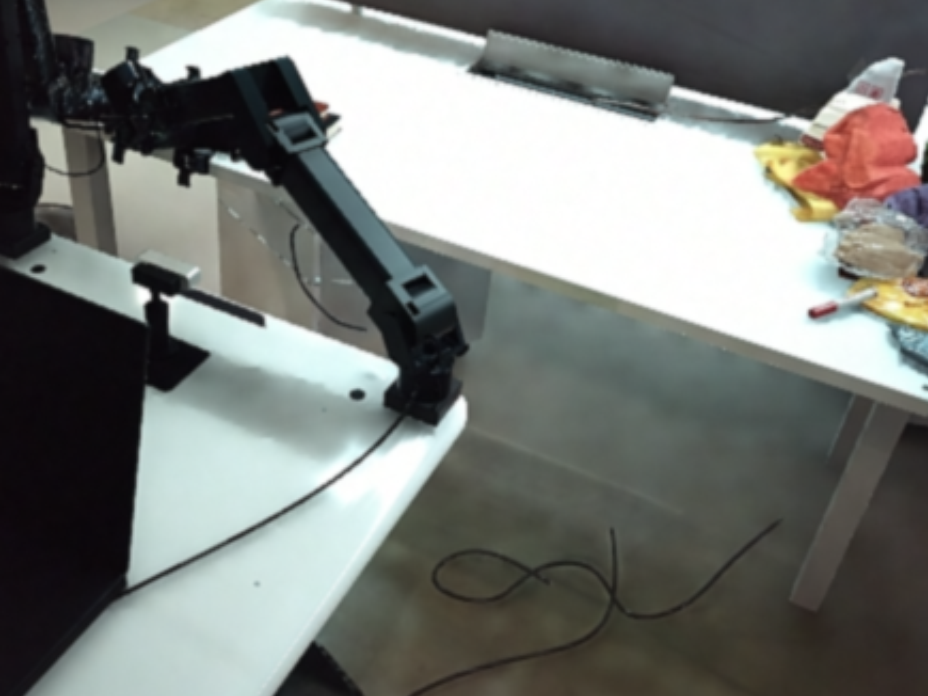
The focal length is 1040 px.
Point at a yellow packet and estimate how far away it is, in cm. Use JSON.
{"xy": [922, 306], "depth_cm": 138.7}
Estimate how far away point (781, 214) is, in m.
1.597
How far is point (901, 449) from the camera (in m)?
2.311
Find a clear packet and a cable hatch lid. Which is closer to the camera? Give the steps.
Clear packet: at (856, 238), depth ≈ 142.2 cm
Cable hatch lid: at (643, 80), depth ≈ 190.2 cm
Comparison: 142.2 < 190.2
Closer: clear packet
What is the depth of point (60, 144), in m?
3.176
